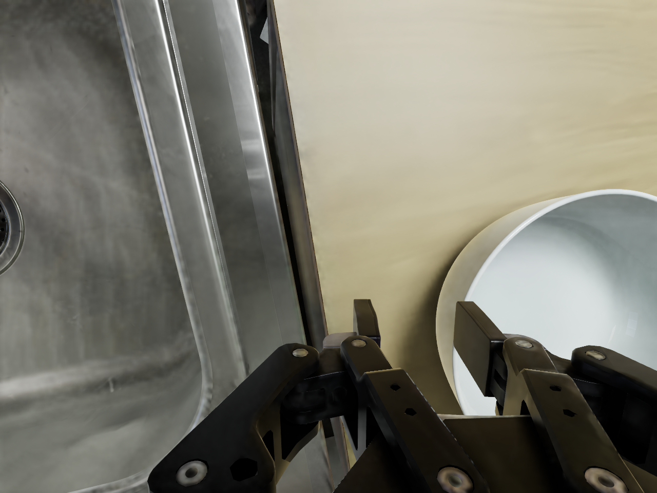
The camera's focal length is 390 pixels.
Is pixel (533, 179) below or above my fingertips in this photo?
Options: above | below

above

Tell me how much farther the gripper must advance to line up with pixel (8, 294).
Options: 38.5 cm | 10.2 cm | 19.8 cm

19.8 cm

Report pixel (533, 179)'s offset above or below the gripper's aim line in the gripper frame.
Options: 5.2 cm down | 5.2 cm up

5.2 cm up

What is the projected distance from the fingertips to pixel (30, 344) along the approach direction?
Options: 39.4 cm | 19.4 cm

19.4 cm

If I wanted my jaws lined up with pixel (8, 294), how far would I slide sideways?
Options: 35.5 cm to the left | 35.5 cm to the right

35.5 cm to the left

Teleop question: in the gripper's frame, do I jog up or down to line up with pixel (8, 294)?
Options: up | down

down

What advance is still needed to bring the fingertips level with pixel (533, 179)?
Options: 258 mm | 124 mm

124 mm

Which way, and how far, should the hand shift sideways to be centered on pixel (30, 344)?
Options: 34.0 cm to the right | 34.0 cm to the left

34.0 cm to the left

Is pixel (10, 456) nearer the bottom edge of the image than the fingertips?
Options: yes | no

yes

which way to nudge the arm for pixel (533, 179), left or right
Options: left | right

right

